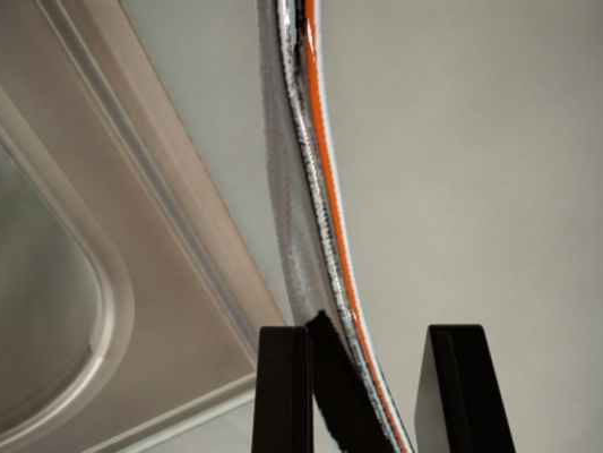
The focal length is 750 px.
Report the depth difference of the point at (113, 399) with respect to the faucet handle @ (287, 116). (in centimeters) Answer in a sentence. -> With the faucet handle @ (287, 116) set to zero depth, the point at (113, 399) sits at 12.3 cm.
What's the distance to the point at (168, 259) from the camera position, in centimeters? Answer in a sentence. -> The point at (168, 259) has a depth from the camera of 17.8 cm.
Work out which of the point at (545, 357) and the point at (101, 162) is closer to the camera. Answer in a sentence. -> For the point at (545, 357) versus the point at (101, 162), closer to the camera is the point at (101, 162).
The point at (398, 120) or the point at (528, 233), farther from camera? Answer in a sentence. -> Given the point at (398, 120) and the point at (528, 233), the farther one from the lens is the point at (528, 233).
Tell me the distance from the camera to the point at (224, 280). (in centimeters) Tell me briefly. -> The point at (224, 280) is at a depth of 18.6 cm.
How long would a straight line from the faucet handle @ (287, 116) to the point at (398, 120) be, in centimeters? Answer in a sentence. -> A string stretched from the faucet handle @ (287, 116) to the point at (398, 120) would measure 9.6 cm.
